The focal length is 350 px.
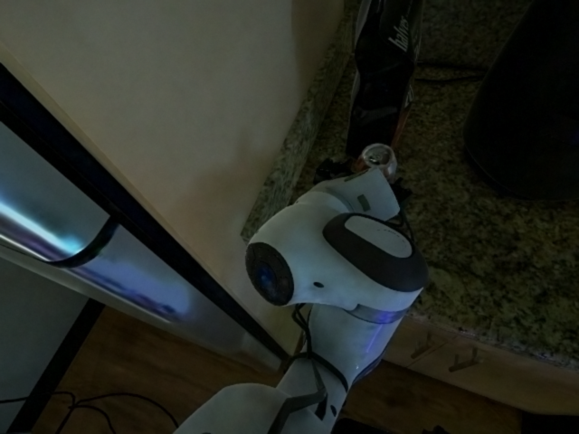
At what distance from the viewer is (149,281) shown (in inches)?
16.41

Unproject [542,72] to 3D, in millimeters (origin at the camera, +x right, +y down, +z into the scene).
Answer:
(341, -195, 471)

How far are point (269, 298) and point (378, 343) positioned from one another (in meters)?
0.128

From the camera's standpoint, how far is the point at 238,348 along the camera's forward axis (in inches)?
31.78

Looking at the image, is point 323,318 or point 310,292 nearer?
point 310,292

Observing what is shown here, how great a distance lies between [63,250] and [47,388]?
1558mm

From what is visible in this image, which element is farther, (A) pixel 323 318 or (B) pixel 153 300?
(B) pixel 153 300

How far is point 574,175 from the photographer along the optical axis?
1.722 feet

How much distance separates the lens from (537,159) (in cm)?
53.4

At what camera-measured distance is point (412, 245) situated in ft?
1.160

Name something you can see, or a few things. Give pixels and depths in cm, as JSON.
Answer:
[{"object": "air fryer", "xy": [560, 180], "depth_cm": 54.1}]

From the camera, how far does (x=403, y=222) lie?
447mm

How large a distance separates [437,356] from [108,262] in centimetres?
87.4

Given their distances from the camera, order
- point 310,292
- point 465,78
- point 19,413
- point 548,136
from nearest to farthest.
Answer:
1. point 310,292
2. point 548,136
3. point 465,78
4. point 19,413

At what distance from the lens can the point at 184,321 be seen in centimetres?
54.1

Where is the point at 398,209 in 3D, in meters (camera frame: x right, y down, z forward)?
(0.132, -0.009, 0.423)

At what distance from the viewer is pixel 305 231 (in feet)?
1.156

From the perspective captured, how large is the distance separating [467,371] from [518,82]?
2.525 ft
